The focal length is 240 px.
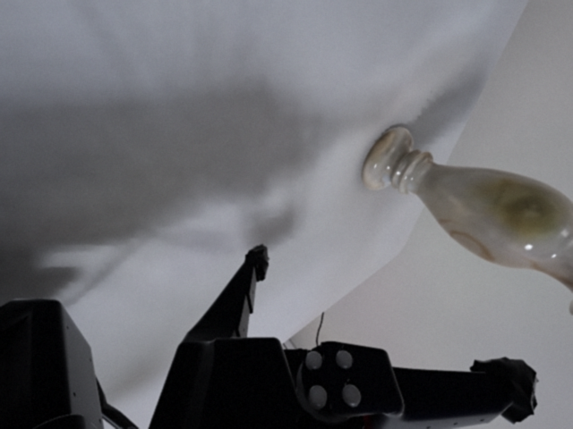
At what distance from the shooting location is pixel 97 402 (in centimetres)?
9.2

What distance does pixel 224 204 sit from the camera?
7.05 inches

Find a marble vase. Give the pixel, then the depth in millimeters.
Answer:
[485, 197], 185 millimeters

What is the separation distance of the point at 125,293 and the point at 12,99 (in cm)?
12.8

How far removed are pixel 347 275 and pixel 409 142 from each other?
0.271 m

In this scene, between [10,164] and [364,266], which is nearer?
[10,164]

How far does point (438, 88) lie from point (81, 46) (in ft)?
1.023

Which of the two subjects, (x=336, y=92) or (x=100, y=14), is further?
(x=336, y=92)

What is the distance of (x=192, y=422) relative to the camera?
0.068 meters

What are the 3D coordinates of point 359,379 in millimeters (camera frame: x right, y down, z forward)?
(23, 51, 75)

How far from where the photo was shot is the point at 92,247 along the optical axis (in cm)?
13.9

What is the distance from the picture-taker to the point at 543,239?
16.6 centimetres

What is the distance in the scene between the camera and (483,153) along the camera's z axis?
62.6 cm

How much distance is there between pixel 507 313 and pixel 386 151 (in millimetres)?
798

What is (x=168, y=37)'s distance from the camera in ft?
0.352

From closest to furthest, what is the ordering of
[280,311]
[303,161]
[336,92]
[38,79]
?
1. [38,79]
2. [336,92]
3. [303,161]
4. [280,311]

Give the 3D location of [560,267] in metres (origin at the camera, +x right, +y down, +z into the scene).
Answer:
(0.191, 0.037, 0.168)

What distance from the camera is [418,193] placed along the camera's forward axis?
0.784ft
